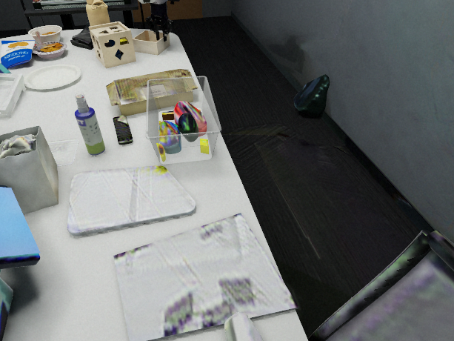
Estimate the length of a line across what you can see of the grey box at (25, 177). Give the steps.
Real span ≈ 20.8 cm
Edge pixels: (11, 132), (36, 211)
Span in pixels = sqrt((36 - 11)^2 + (211 - 132)^2) = 83 px
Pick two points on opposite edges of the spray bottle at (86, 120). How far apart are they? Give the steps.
Real span ≈ 19.1 cm
Edge pixels: (77, 92), (98, 154)
Span in pixels = sqrt((98 - 77)^2 + (154 - 92)^2) = 65 px
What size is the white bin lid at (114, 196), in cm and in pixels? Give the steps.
Real span ≈ 27.3 cm
Edge pixels: (68, 206), (179, 184)
Span in pixels = sqrt((179 - 68)^2 + (206 - 184)^2) = 113 px
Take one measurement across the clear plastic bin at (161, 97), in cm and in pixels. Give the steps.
Real span ≈ 20.1 cm
Edge pixels: (145, 122), (218, 117)
Span in pixels = sqrt((218 - 145)^2 + (122 - 117)^2) = 73 px
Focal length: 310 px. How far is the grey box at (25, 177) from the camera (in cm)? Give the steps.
Distance from the camera = focal length * real span / span in pixels = 310 * 20.8 / 83 = 77.7 cm
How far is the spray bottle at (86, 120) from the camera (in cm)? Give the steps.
Distance from the camera = focal length * real span / span in pixels = 310 * 19.1 / 65 = 91.1 cm
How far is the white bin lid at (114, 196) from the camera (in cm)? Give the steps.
Distance from the camera = focal length * real span / span in pixels = 310 * 27.3 / 113 = 74.9 cm
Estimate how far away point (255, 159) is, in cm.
203.4
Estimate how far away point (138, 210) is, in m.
0.75
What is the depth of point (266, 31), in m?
3.20
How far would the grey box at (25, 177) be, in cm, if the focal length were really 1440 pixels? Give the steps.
Distance from the camera = focal length * real span / span in pixels = 1440 * 20.8 / 83 = 360.9 cm
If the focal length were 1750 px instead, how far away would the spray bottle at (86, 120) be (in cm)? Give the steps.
Distance from the camera = focal length * real span / span in pixels = 1750 * 19.1 / 65 = 514.2 cm
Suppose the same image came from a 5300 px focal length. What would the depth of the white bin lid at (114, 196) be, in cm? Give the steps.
Distance from the camera = focal length * real span / span in pixels = 5300 * 27.3 / 113 = 1280.4 cm
